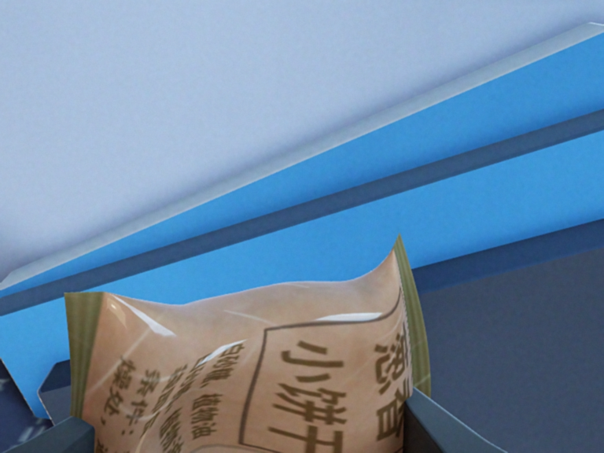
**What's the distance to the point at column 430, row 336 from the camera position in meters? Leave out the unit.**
0.184

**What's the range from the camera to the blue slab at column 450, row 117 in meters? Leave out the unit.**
0.192

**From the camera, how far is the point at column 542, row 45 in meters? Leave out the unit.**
0.195

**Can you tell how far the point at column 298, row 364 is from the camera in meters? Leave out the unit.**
0.093

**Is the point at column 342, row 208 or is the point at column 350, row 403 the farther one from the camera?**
point at column 342, row 208

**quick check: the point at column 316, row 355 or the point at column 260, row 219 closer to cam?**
point at column 316, row 355

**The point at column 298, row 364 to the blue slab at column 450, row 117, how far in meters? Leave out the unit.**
0.121

